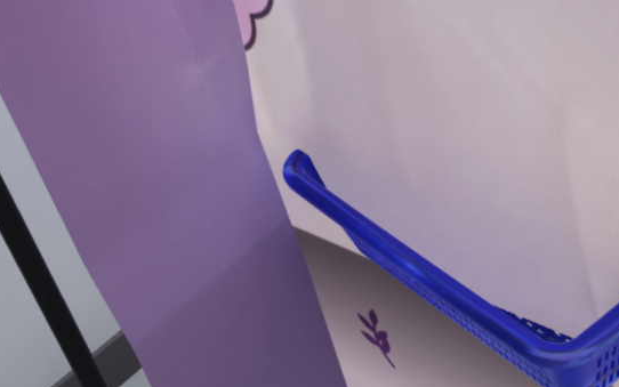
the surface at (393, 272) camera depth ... 98.1 centimeters
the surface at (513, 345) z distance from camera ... 77.2 centimeters
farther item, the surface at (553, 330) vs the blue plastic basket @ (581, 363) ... The surface at (553, 330)
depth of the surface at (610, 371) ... 83.0 centimeters
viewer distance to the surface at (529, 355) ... 76.2 centimeters
